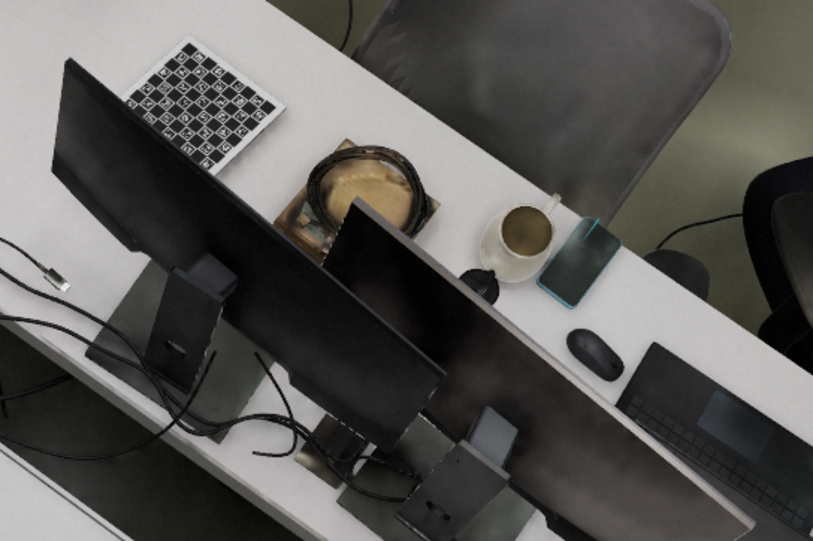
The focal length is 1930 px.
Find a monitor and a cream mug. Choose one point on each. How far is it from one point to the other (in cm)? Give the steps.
Monitor: pixel (212, 253), depth ≈ 243.2 cm
Cream mug: pixel (526, 244), depth ≈ 283.7 cm
Gap across the image ≈ 45.1 cm
Depth gap = 283.7 − 243.2 = 40.5 cm
Distance = √(gap across the image² + depth gap²) = √(45.1² + 40.5²) = 60.6 cm
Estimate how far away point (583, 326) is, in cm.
289.6
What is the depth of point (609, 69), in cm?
292.8
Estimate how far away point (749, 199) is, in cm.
341.3
